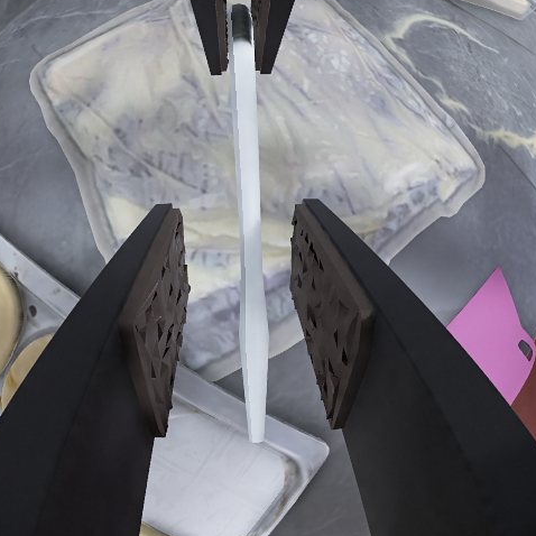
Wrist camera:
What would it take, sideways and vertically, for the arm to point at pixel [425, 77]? It needs 173 millimetres right and 75 millimetres up.
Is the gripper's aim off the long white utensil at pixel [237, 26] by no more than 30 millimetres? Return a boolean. False
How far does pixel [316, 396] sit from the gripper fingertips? I estimate 152 millimetres.
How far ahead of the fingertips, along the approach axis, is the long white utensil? Around 46 millimetres to go.
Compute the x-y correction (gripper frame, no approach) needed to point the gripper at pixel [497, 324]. You'd move 201 millimetres right and 98 millimetres down.
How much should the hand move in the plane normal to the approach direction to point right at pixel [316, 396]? Go 52 millimetres right and 130 millimetres down.
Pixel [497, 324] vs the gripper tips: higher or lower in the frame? Pixel [497, 324] is lower in the frame.
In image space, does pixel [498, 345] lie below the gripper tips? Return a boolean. True.
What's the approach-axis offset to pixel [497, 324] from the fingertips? 75 millimetres forward.
